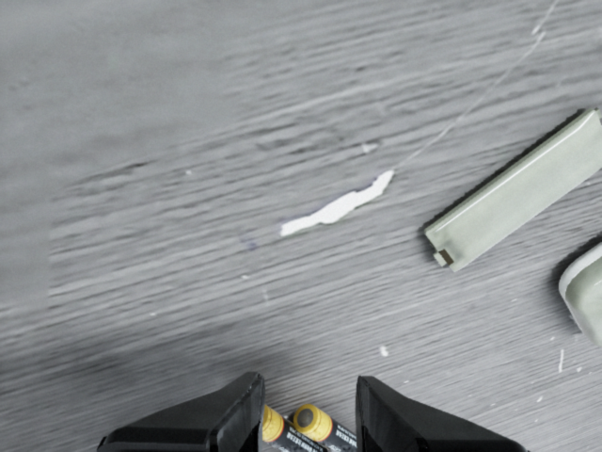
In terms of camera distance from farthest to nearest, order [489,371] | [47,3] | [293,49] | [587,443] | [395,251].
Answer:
[587,443] > [489,371] > [395,251] > [293,49] > [47,3]

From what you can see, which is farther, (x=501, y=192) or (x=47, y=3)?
(x=501, y=192)

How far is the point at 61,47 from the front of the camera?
0.440 ft

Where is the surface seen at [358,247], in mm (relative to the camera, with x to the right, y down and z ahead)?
(17, 6, 198)

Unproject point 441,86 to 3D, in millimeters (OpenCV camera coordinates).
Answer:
(36, -36, 171)

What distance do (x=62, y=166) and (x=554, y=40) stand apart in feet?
0.418

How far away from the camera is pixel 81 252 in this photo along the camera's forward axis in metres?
0.166

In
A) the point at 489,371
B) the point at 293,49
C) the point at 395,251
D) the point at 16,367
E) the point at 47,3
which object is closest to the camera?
the point at 47,3

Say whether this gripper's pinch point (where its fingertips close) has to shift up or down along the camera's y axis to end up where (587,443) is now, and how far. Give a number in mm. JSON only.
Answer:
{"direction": "down", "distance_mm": 62}

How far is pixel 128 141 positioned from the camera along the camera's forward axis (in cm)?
15.2

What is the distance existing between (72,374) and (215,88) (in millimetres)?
96

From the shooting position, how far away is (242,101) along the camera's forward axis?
15.5cm

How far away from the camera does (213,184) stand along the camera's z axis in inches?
6.56

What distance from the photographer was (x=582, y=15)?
173mm

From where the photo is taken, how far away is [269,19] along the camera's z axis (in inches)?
5.71

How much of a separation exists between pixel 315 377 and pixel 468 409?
8.6 centimetres

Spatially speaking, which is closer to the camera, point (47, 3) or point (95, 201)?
point (47, 3)

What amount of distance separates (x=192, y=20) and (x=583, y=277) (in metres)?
0.158

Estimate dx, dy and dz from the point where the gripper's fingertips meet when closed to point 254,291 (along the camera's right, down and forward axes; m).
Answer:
(-0.016, -0.030, 0.003)

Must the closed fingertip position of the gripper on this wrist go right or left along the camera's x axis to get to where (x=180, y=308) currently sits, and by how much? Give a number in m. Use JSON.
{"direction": "left", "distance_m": 0.037}

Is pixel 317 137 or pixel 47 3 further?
pixel 317 137

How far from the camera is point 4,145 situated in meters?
0.143

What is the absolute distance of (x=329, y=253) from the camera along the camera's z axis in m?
0.196

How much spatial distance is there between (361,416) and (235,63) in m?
0.098

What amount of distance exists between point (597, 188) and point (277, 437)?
5.30 inches

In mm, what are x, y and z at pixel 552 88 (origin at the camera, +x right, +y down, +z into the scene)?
(70, -38, 185)

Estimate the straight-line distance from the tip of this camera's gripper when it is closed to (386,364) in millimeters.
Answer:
56
